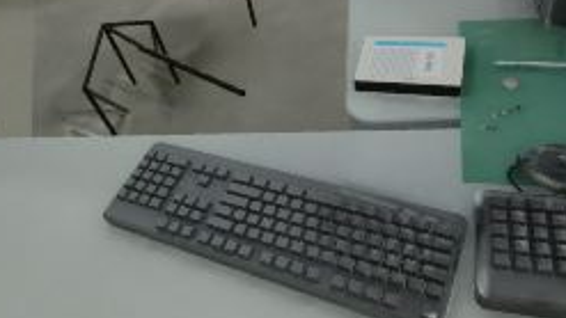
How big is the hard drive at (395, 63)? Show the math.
True size ≈ 14.5 cm
Edge pixels: (358, 61), (462, 67)
Size in pixels = √((462 − 358)² + (67 − 61)²) = 104 px
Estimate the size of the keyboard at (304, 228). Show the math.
True size ≈ 43.8 cm
Edge pixels: (133, 172), (455, 279)
Size in pixels = √((455 − 133)² + (279 − 172)²) = 339 px
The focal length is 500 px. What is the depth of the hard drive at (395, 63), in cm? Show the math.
Depth = focal length × true size / size in pixels = 500 × 14.5 / 104 = 69.7 cm
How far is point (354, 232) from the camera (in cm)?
59.9
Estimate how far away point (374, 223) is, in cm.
59.1
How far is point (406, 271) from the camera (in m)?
0.545
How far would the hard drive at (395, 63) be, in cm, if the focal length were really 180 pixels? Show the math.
Depth = focal length × true size / size in pixels = 180 × 14.5 / 104 = 25.1 cm
